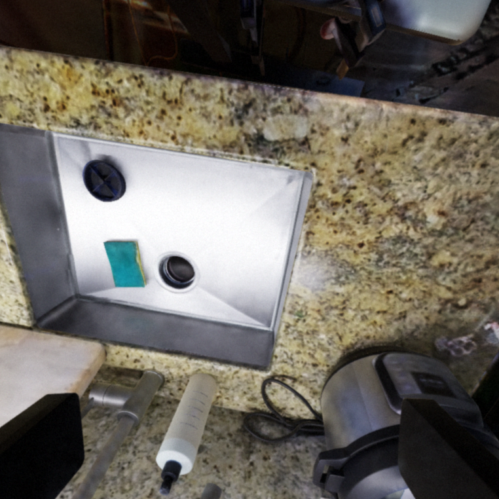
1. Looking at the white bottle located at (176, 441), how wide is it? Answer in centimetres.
I'd say 5.9 cm.
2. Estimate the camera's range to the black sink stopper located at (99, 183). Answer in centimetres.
56.0 cm.
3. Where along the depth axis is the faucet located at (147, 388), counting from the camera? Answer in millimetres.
Close to 548 mm.
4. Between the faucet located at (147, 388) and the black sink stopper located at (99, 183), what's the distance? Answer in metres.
Roughly 0.437 m in a straight line.
